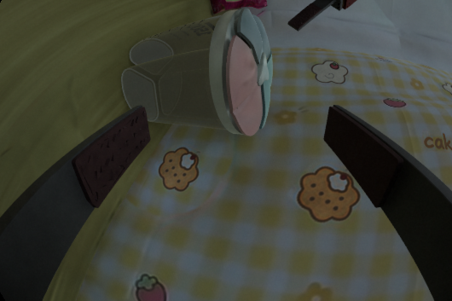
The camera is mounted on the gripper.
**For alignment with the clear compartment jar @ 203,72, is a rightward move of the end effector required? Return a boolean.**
false

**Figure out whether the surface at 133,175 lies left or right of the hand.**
left

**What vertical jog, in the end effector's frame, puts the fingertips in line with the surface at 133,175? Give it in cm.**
down 10.6 cm

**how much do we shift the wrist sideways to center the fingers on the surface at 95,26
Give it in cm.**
left 15.3 cm

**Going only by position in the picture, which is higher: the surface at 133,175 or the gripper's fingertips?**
the gripper's fingertips

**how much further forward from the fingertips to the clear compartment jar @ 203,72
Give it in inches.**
2.6 in

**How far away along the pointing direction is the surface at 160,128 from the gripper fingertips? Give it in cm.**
16.3 cm

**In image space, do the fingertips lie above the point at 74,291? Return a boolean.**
true

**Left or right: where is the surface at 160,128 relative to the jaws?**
left

